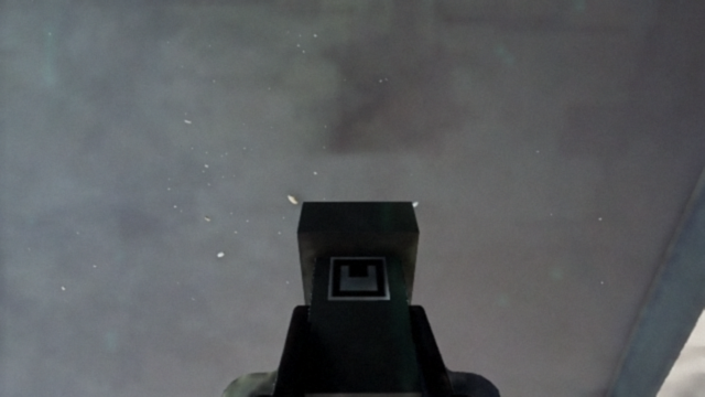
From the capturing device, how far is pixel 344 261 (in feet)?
0.42

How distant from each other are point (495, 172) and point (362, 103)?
0.08 meters

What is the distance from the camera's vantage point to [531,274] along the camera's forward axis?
0.23 m

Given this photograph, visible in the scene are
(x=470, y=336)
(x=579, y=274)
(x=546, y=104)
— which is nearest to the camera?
(x=546, y=104)

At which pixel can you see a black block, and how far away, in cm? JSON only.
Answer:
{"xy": [339, 290], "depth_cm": 11.6}

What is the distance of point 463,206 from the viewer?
206 millimetres

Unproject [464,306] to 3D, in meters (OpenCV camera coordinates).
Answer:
(0.076, 0.073, 0.248)

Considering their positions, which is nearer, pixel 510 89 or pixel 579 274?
pixel 510 89

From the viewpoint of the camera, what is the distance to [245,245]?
22.4 centimetres

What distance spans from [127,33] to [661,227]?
0.966 feet

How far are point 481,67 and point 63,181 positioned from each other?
22.7cm

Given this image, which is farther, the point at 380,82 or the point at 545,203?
the point at 545,203

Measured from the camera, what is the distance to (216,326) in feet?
0.87

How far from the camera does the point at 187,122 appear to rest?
0.18 metres

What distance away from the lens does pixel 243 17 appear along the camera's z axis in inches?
6.19

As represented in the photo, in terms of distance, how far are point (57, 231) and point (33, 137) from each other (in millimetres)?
62

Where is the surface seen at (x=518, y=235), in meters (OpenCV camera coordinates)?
(0.097, 0.022, 0.216)

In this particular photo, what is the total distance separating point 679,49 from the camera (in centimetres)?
16.0
